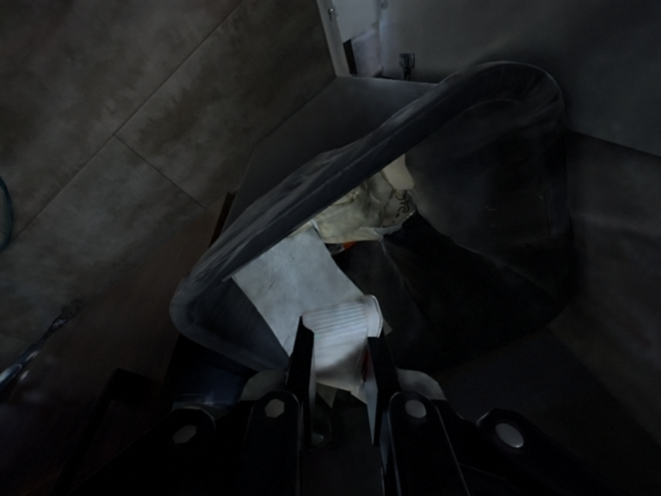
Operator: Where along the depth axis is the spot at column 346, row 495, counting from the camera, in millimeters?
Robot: 627 millimeters, roughly.
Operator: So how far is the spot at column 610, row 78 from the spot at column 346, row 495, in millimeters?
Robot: Looks like 850 millimeters.
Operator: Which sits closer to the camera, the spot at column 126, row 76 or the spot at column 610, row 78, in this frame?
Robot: the spot at column 610, row 78
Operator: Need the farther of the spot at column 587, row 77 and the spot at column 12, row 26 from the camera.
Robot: My answer is the spot at column 12, row 26.
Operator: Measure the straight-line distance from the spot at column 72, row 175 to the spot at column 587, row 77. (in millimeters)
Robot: Roughly 968 millimeters.
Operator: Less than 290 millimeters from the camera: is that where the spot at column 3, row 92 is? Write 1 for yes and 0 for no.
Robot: 0
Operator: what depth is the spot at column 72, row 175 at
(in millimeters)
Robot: Somewhere near 667 millimeters.
